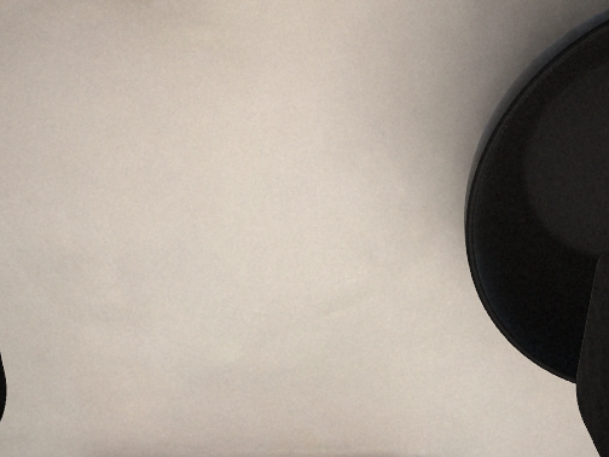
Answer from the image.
How far is the point at (x=518, y=328) from me, looking through this camera?
=> 321 mm.
Estimate how far the point at (x=373, y=21) lies from the point at (x=572, y=146) in the physical scene.
=> 105 mm.
Which is further off, the point at (x=373, y=21) or the point at (x=48, y=341)?
=> The point at (x=48, y=341).
How far is the point at (x=572, y=146) from where the picture was taken?
=> 343 mm.
How far does the point at (x=187, y=108) lie from the point of view of this shot?
=> 352 mm.
Depth of the point at (x=556, y=117) from the viewer?
=> 338 mm.
